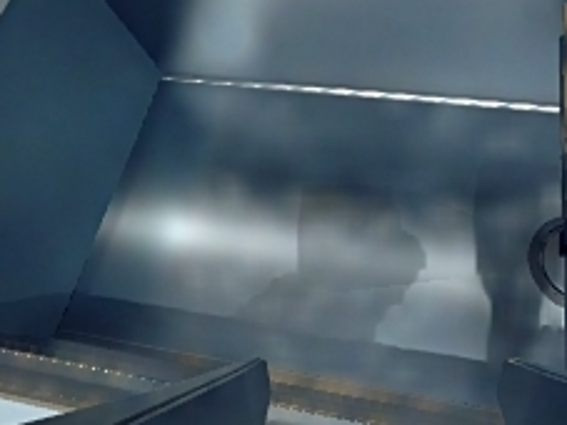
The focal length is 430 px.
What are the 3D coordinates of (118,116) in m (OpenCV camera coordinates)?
(-0.198, -0.124, 0.596)

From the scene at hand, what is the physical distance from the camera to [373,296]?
0.465 metres

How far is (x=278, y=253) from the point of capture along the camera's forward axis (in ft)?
1.688

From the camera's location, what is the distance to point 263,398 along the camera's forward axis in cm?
9.2

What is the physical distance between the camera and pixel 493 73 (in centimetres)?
46.3

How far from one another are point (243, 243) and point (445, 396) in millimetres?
282

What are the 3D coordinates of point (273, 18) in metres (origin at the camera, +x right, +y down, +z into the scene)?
(-0.003, -0.221, 0.490)

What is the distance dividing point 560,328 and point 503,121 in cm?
25.5

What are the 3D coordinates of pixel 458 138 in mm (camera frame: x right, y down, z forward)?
(226, -93, 501)

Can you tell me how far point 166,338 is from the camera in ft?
1.690

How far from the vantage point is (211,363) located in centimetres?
48.7

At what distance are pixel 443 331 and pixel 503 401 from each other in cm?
37.8

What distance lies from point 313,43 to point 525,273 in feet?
1.190

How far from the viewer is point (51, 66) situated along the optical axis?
0.497m

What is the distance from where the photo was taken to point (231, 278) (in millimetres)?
520

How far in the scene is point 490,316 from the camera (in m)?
0.421

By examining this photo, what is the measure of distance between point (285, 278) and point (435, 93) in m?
0.303
